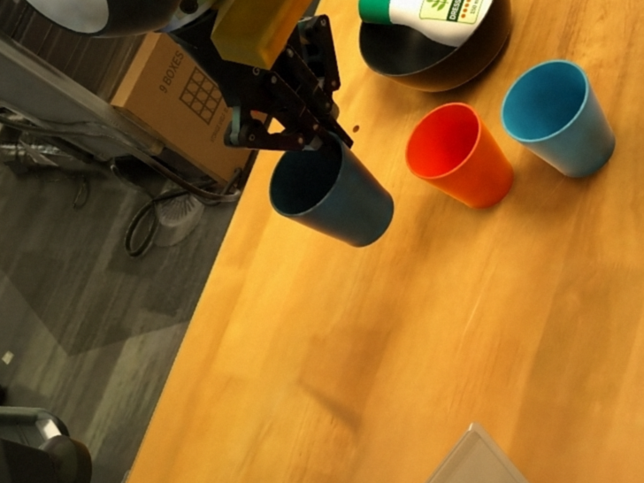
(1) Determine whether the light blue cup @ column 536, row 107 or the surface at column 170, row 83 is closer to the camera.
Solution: light blue cup @ column 536, row 107
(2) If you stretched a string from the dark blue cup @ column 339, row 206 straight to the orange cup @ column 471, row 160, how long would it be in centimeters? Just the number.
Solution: 14.1
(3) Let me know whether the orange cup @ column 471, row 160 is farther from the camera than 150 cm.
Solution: nope
